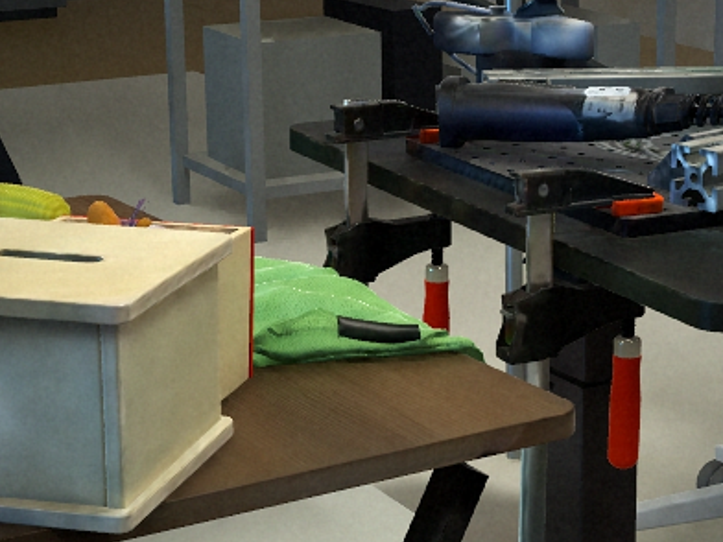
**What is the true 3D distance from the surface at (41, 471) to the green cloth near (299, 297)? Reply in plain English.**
The distance separating the surface at (41, 471) and the green cloth near (299, 297) is roughly 36 cm.

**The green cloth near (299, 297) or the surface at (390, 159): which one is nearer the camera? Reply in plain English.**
Of the green cloth near (299, 297) and the surface at (390, 159), the lower depth value goes to the green cloth near (299, 297).

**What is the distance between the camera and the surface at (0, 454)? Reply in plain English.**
Judging by eye, the surface at (0, 454) is 105 cm from the camera.

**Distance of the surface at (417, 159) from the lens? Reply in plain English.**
The surface at (417, 159) has a depth from the camera of 163 cm.

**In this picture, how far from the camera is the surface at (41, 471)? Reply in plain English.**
Relative to the camera, the surface at (41, 471) sits at a depth of 105 cm.

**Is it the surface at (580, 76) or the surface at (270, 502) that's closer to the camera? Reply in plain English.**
Depth-wise, of the surface at (580, 76) and the surface at (270, 502), the nearer is the surface at (270, 502).

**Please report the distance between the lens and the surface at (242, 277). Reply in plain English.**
Judging by eye, the surface at (242, 277) is 123 cm from the camera.

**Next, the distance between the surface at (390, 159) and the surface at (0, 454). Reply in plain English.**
As the crow flies, the surface at (390, 159) to the surface at (0, 454) is 63 cm.

